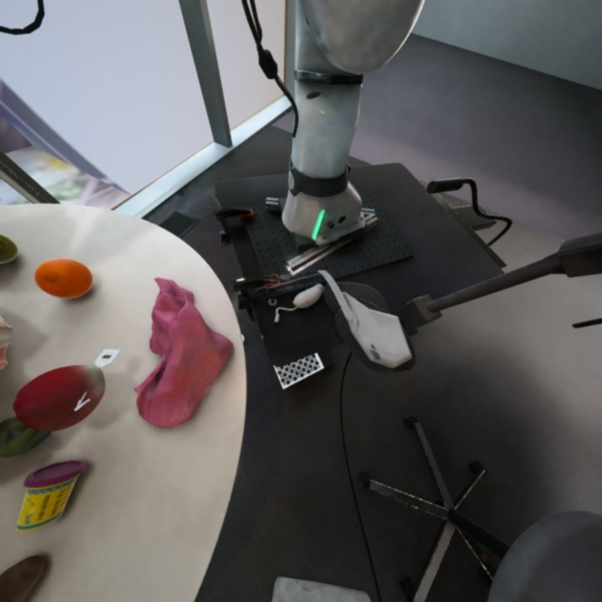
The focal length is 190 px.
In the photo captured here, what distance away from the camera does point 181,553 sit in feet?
0.87

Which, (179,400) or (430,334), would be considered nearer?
(179,400)

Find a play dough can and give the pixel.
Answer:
[39, 510]

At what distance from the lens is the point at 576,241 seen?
0.907 ft

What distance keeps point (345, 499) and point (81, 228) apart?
54.67 inches

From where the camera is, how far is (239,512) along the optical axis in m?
0.83

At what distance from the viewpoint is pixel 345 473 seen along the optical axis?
931mm

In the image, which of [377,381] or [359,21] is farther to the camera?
[377,381]

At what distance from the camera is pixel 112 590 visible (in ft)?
0.81

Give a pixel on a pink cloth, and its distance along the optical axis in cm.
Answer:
[190, 335], 32.1 cm

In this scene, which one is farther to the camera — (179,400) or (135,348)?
(135,348)

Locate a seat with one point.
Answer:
[540,570]

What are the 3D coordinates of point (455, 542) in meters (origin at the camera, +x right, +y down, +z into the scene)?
(0.693, 1.083, 0.865)

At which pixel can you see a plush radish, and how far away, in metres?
(60, 392), 0.245 metres

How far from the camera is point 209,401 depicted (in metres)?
0.35

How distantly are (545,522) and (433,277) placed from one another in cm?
61.4

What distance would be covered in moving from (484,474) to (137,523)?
1357 millimetres

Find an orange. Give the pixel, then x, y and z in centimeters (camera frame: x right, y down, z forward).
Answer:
(66,277), at (-43.7, -4.3, 36.0)

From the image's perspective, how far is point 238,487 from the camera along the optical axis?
0.87 meters

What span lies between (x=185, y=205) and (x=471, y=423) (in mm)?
2460

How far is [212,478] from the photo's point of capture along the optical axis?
0.30 meters

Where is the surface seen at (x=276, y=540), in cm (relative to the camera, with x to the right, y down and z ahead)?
(-10.4, 100.4, 81.0)
